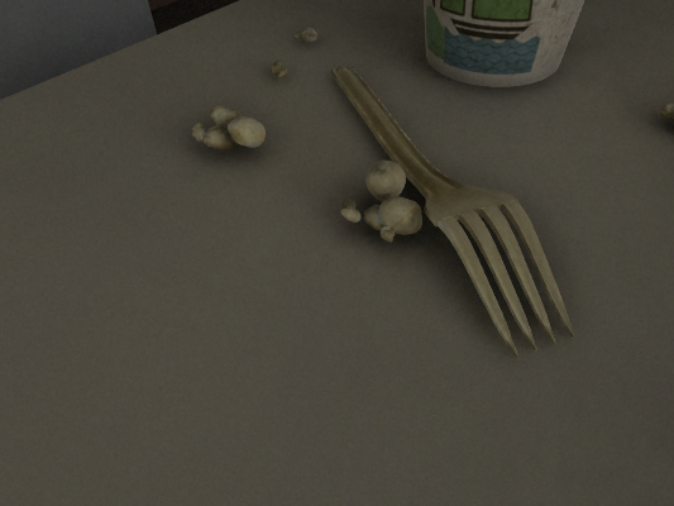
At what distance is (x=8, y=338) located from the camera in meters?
0.142

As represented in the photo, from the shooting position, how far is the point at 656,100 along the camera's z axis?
21.2 cm

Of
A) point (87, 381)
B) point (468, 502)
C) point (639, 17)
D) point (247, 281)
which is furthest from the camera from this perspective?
point (639, 17)

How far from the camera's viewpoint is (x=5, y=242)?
0.169 metres

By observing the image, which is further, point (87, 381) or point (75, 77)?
point (75, 77)

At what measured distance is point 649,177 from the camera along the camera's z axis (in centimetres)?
17.9

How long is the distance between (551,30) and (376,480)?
17.9 cm

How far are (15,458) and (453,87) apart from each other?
0.644ft

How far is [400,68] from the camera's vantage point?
9.44 inches

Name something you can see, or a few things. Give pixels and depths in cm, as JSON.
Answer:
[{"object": "cream plastic utensil", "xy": [448, 191], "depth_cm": 16.2}]

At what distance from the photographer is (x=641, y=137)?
19.5cm

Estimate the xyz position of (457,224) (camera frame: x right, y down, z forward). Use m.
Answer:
(0.032, -0.008, 0.145)

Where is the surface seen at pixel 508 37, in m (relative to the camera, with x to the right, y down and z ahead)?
(0.065, -0.082, 0.206)

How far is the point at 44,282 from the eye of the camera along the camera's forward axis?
0.512 feet

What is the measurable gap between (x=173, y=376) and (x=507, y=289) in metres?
0.085

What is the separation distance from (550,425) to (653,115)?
143 mm

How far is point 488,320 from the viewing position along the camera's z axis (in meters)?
0.140

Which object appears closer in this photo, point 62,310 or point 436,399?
point 436,399
